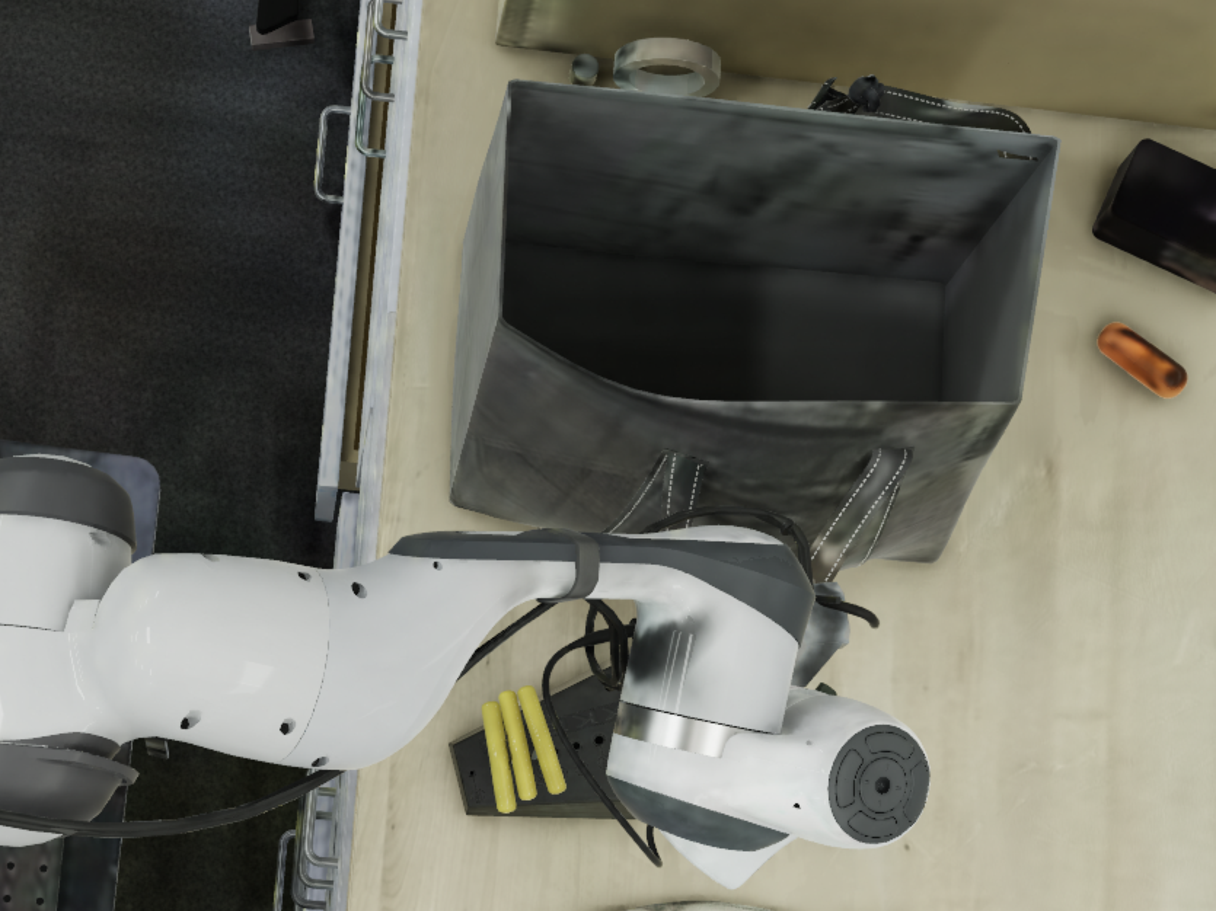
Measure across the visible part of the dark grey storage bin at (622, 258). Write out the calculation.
Real size ≈ 41.0 cm
Opposite edges: (461, 270), (1028, 357)
Apparent size = sqrt((1028 - 461)^2 + (357 - 270)^2) = 574 px
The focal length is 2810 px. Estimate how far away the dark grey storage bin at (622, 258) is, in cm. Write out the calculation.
Depth = focal length * real size / apparent size = 2810 * 41.0 / 574 = 200.7 cm
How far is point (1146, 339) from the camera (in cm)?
224.9
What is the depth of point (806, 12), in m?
2.148
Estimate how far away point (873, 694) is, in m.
2.161
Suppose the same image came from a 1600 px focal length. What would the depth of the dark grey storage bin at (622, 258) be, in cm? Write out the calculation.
Depth = focal length * real size / apparent size = 1600 * 41.0 / 574 = 114.3 cm
